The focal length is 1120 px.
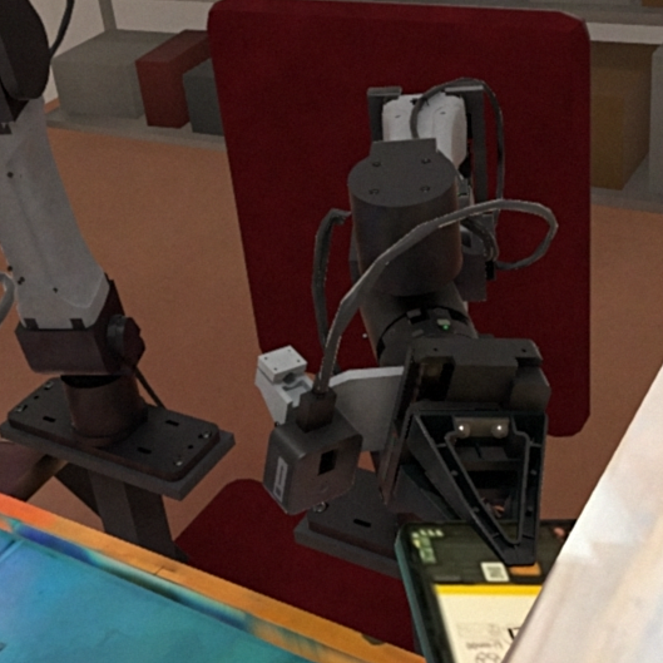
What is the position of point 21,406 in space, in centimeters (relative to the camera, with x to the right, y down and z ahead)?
(-28.3, 6.9, 101.6)

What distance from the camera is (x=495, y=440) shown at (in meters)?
0.554

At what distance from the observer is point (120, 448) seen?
95.3 centimetres

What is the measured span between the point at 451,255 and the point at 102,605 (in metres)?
0.412

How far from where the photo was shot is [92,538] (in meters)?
0.871

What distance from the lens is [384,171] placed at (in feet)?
1.935

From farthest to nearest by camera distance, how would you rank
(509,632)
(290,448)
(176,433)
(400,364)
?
1. (176,433)
2. (400,364)
3. (290,448)
4. (509,632)

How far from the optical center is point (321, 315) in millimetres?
616

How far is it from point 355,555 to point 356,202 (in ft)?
1.147

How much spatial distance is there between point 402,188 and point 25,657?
0.455 meters

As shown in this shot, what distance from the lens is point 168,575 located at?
0.829 m

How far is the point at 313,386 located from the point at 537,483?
0.114 m

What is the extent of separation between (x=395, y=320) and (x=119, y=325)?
0.347 meters

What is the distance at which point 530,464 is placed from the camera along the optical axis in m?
0.552

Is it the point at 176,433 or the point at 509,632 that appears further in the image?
the point at 176,433

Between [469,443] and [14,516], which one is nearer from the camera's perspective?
[469,443]

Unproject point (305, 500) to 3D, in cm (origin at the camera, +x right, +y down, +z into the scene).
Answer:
(-1.3, 8.2, 55.3)

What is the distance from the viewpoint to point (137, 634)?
31.80 inches

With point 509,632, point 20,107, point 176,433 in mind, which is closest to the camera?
point 509,632

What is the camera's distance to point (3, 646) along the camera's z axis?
0.810 meters

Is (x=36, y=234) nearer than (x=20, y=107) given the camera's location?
No

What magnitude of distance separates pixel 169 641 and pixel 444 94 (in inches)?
17.88

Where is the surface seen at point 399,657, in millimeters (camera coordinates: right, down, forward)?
(43, 211, 748)
